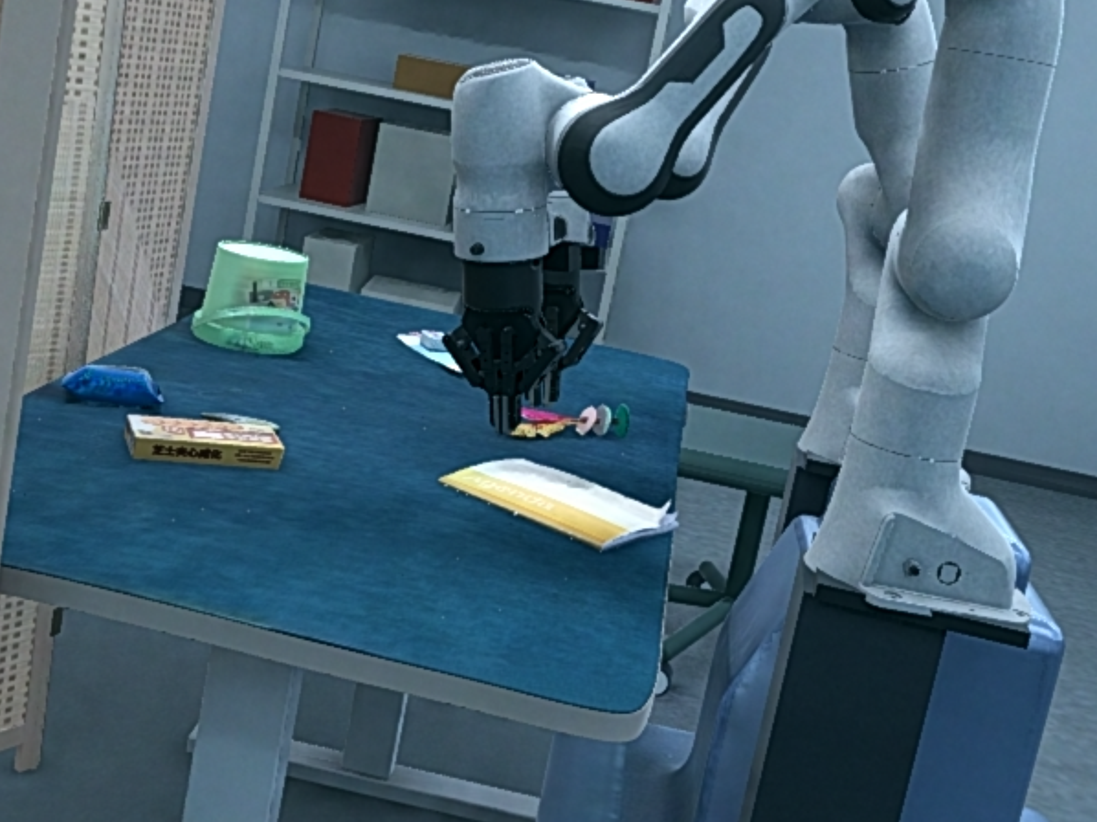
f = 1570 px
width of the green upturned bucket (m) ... 0.13
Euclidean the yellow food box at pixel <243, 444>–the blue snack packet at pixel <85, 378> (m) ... 0.23
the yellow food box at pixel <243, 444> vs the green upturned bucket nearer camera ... yellow food box
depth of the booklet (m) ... 1.62
